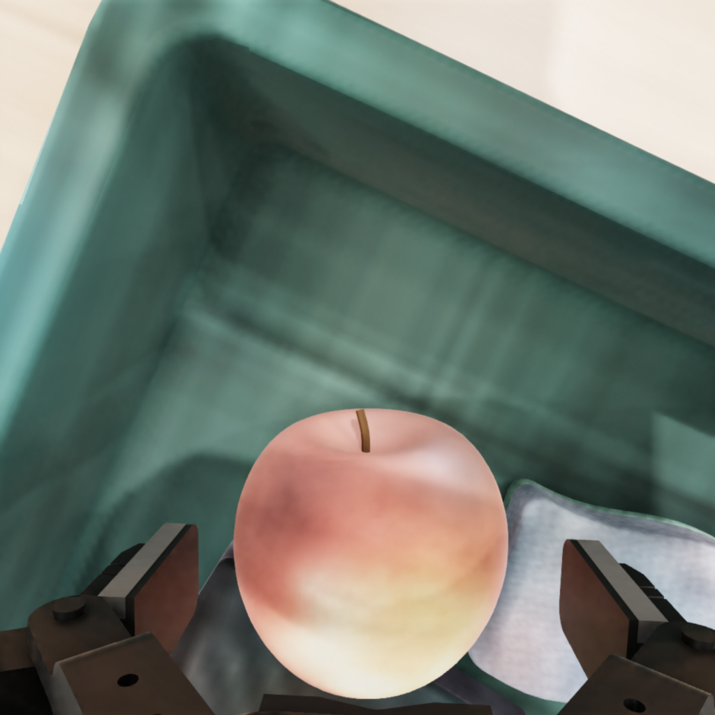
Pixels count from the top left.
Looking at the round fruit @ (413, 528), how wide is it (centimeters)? Approx. 6.8 cm
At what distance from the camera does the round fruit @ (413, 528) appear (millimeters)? Approx. 137 mm
